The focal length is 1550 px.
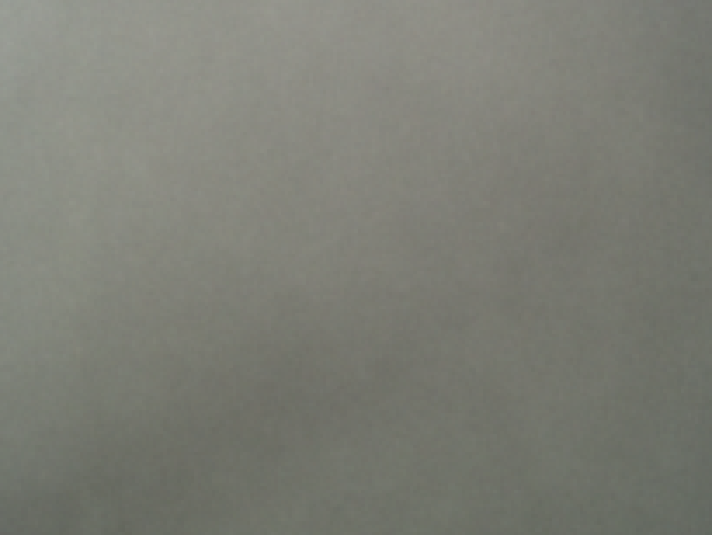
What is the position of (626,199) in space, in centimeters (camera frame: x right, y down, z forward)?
(1.2, -0.3, 7.1)

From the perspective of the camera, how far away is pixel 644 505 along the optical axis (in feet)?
0.253

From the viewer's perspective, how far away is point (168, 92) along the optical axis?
6.9 centimetres

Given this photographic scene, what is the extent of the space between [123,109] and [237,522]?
0.022m

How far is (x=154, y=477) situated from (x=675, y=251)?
27mm

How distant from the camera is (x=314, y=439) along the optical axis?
76 mm

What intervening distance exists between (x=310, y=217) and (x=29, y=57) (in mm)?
15

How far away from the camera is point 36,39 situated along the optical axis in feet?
0.222

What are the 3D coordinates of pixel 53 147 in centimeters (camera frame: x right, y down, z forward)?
(-1.4, -0.5, 7.0)

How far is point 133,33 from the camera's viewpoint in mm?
68

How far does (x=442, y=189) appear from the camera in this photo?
71 mm

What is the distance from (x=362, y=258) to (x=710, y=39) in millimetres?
18

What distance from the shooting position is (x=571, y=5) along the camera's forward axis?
0.067m

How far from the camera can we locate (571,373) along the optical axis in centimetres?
7.4

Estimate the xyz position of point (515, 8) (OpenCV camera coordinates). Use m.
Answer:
(0.007, -0.011, 0.067)

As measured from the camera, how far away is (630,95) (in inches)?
2.72
